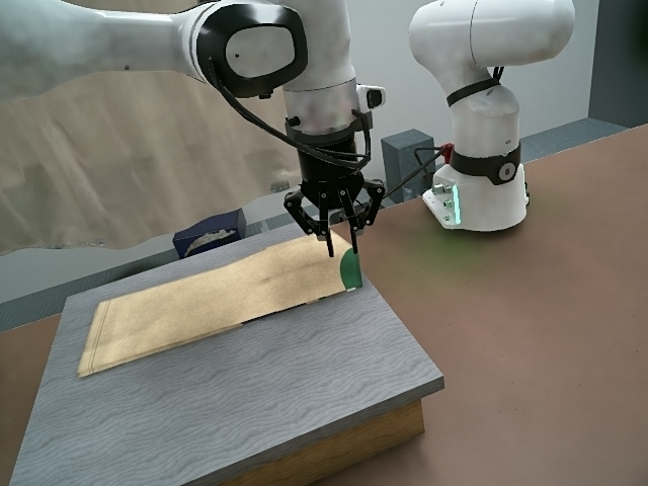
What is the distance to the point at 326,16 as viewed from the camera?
476 mm

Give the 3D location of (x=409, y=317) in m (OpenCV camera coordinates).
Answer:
(0.135, 0.117, 0.724)

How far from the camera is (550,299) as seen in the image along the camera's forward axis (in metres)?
0.697

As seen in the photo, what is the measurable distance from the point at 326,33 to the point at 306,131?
11.3cm

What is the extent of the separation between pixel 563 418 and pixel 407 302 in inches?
11.27

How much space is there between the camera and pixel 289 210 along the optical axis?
61.0 cm

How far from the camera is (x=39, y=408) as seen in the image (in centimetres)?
55.5

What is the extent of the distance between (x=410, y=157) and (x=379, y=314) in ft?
6.540

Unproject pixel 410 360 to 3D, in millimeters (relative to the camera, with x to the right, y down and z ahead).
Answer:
(95, 130, 504)

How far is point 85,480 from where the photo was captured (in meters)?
0.454

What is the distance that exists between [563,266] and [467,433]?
36.6 cm

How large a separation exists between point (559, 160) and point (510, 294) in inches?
20.72

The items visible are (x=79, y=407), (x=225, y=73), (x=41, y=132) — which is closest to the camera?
(x=225, y=73)

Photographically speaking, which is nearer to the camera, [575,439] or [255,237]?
[575,439]

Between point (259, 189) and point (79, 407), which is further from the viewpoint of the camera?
point (259, 189)

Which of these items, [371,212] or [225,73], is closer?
[225,73]

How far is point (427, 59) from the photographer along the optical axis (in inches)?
30.18

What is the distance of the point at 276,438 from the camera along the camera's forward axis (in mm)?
452

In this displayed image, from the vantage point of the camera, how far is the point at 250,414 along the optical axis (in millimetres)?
484

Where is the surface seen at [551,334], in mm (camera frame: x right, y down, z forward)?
(316, 127, 638)

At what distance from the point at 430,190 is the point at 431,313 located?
1.224 ft

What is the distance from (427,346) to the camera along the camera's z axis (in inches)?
26.11

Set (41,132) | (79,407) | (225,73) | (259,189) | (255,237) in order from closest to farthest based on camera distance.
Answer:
(225,73) < (79,407) < (255,237) < (41,132) < (259,189)
